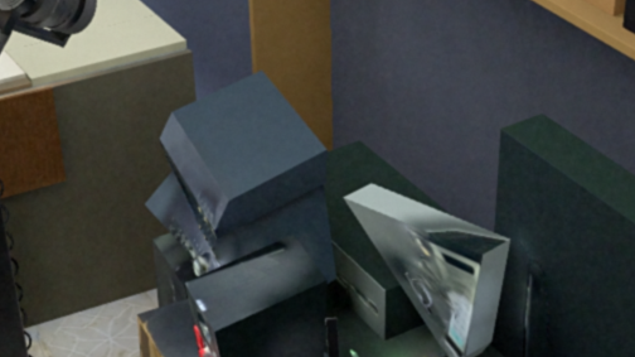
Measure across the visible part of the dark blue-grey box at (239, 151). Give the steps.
Actual span ≈ 25.3 cm
Endpoints: (182, 181), (302, 119)
Apparent span = √((302 - 182)² + (181 - 119)²) = 135 px
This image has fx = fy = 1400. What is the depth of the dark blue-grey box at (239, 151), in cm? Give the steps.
Distance from the camera = focal length × actual span / apparent span = 1400 × 25.3 / 135 = 262.4 cm
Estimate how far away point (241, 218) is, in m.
2.418
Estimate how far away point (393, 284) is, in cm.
263.1
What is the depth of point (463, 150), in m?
3.121
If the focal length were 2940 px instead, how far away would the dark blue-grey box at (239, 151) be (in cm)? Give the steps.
Distance from the camera = focal length × actual span / apparent span = 2940 × 25.3 / 135 = 551.0 cm
